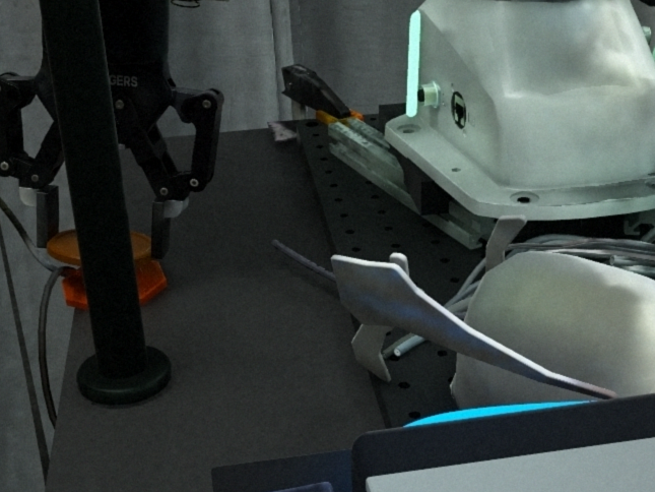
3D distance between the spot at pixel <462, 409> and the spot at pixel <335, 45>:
95 cm.
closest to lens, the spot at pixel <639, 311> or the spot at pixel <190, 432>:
The spot at pixel <639, 311>.
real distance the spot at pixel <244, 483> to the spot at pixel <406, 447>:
8 cm.
